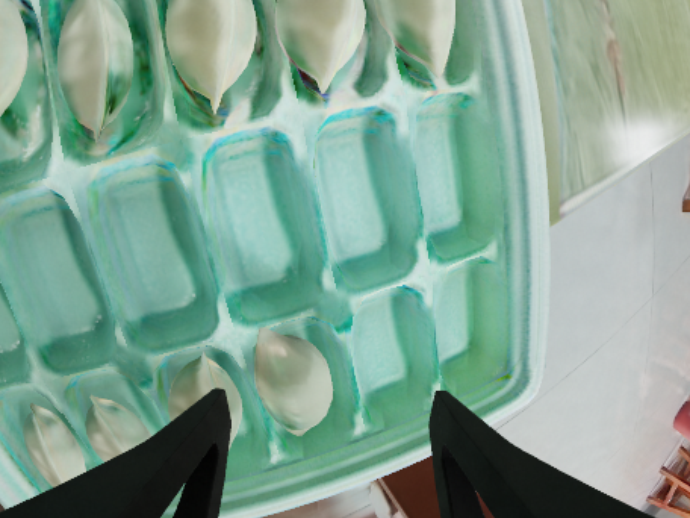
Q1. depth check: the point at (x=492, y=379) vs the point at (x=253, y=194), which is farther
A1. the point at (x=492, y=379)

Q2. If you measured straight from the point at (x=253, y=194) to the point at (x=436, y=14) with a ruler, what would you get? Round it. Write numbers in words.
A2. eight centimetres

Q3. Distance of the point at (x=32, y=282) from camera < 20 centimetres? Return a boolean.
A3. true

